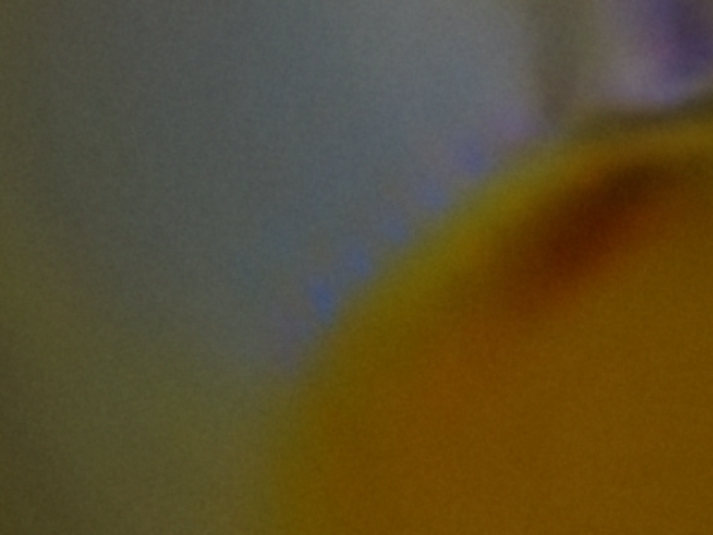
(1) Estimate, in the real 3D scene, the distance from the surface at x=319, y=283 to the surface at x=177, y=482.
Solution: approximately 3 cm
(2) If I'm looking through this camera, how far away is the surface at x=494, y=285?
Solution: approximately 48 cm
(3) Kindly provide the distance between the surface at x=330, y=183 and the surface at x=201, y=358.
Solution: approximately 2 cm
